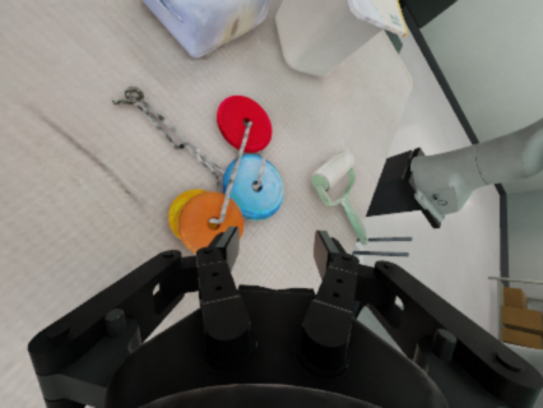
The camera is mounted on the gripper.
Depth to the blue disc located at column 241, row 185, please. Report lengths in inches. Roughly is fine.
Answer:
13
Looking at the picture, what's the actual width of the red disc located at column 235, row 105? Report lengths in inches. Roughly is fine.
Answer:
4
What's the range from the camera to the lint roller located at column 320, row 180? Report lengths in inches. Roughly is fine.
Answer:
15
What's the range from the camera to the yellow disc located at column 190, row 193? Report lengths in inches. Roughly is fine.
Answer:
11
